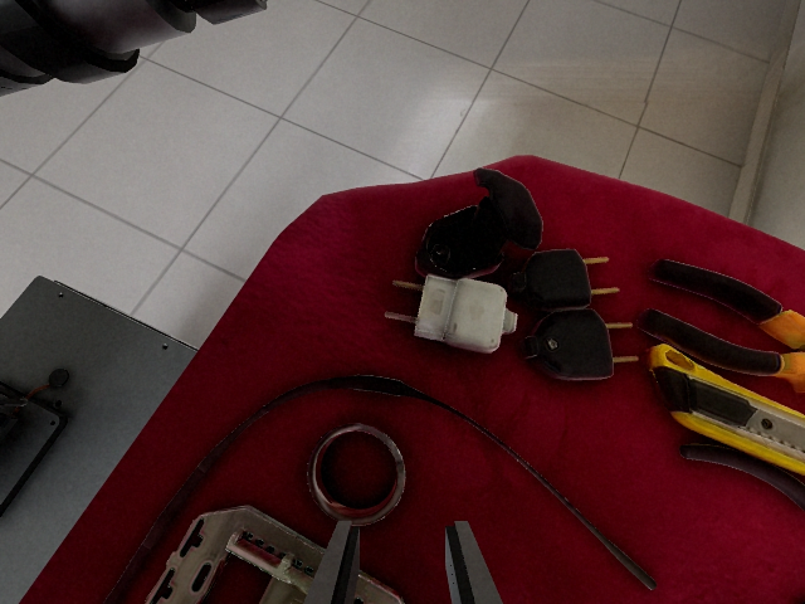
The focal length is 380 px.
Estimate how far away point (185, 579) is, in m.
0.166
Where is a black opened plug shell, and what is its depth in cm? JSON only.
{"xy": [474, 246], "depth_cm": 22.0}
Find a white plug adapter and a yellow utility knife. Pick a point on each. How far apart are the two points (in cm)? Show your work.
White plug adapter: pixel (443, 313), depth ≈ 19.8 cm
Yellow utility knife: pixel (725, 424), depth ≈ 18.0 cm
Offset across the image ≈ 14.3 cm
Depth offset = 19.8 - 18.0 = 1.8 cm
Total distance = √(offset across the image² + depth offset²) = √(14.3² + 1.8²) = 14.4 cm
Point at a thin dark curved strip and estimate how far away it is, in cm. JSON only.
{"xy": [357, 384], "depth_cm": 19.2}
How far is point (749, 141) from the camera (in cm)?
127.3
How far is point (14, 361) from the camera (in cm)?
59.7
